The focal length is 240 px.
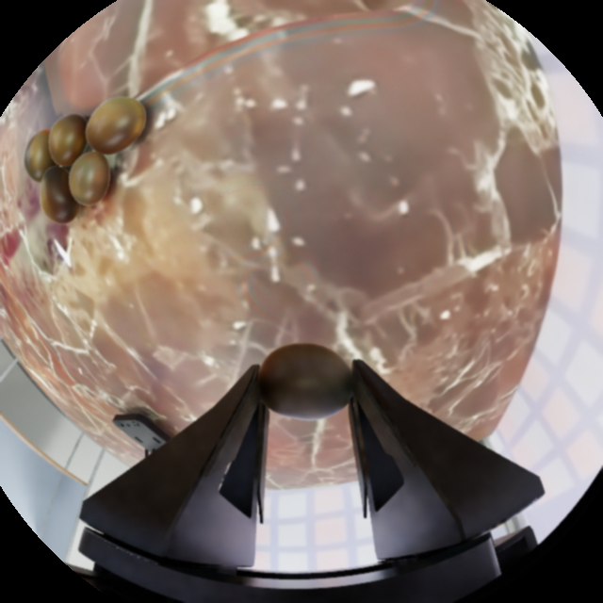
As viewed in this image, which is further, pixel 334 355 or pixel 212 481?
pixel 334 355

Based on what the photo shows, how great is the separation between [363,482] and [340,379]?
0.04 m

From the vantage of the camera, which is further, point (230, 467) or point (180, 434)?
point (230, 467)

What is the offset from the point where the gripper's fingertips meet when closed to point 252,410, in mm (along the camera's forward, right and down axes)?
(-25, -18, 5)

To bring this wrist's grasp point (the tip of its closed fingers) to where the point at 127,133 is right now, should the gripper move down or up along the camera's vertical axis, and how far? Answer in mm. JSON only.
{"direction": "up", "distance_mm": 118}

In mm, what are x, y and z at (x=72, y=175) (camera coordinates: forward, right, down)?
(84, -136, -74)

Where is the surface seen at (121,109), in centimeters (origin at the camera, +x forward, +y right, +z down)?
(7.2, -9.3, -9.8)

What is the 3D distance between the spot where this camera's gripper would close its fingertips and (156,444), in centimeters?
28.1

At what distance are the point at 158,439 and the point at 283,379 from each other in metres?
0.27

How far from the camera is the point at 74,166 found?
8.2cm

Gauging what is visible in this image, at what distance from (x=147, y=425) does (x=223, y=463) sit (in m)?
0.26

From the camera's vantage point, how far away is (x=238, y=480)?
0.07 m

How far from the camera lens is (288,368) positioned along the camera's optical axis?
0.08 metres

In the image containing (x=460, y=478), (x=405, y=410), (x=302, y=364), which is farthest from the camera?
(x=302, y=364)

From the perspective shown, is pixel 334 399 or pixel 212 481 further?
pixel 334 399

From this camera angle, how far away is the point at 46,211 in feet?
0.30

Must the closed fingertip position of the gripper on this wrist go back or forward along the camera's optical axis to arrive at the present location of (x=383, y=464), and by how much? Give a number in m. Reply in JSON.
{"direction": "back", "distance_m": 0.027}

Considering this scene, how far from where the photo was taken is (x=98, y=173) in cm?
8.9

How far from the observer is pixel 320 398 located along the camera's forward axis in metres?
0.08

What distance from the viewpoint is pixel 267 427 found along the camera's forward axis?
0.09 m

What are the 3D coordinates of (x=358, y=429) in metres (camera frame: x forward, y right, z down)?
(0.084, 0.022, 0.050)

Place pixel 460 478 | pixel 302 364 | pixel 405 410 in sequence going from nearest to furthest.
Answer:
pixel 460 478, pixel 405 410, pixel 302 364

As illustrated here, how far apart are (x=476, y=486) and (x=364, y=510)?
58 millimetres

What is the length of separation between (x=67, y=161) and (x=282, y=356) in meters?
0.18

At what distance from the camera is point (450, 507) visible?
0.02 m

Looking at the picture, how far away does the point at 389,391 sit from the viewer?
6.7 cm

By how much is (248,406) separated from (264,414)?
0.02 meters
